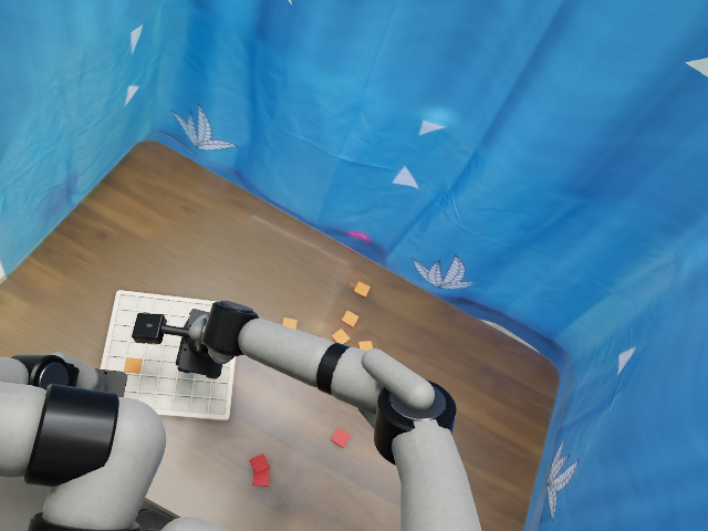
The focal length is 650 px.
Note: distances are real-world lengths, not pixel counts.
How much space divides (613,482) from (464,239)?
0.46 m

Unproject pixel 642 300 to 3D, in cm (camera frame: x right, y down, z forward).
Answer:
(50.4, 6.1, 114.5)

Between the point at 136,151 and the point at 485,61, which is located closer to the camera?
the point at 485,61

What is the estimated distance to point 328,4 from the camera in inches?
36.13

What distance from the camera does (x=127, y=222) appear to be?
1.24 meters

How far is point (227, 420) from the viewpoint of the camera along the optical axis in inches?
43.55

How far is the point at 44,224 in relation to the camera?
1169 mm

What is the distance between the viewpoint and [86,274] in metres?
1.17

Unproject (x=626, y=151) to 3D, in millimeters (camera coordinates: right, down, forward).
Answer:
(391, -164, 939)

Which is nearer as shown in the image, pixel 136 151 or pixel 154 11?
pixel 154 11

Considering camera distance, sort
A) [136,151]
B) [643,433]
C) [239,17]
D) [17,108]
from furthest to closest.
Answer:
[136,151] > [239,17] > [643,433] > [17,108]

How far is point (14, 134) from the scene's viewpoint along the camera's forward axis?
0.93 meters

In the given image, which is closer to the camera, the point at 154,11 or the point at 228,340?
the point at 228,340

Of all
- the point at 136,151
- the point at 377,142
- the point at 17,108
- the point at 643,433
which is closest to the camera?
the point at 17,108

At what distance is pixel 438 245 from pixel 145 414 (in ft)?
2.42

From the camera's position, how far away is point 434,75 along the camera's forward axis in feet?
3.24

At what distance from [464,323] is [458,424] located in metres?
0.21

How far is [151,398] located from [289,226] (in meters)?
0.44

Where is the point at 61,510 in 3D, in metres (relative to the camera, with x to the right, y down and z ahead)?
(-0.249, 0.209, 0.558)

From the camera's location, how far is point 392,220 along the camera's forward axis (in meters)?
1.32

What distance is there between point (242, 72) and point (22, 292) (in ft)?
1.76

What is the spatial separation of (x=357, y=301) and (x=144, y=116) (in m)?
0.56

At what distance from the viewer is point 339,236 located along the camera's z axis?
4.763 ft
